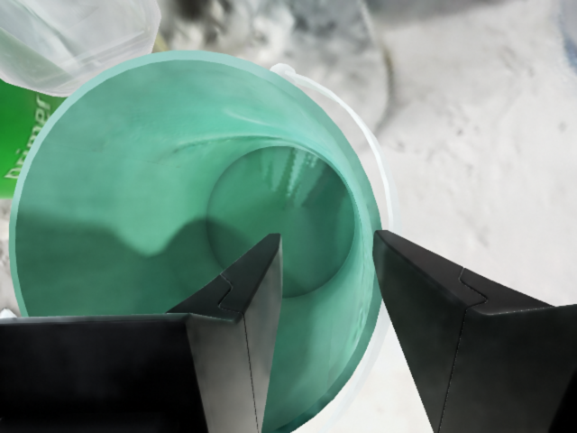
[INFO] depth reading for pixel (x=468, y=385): 6.1 centimeters
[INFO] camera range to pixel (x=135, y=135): 20.4 centimeters
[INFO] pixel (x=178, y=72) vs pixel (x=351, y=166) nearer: pixel (x=351, y=166)
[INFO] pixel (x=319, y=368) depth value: 16.7 centimeters
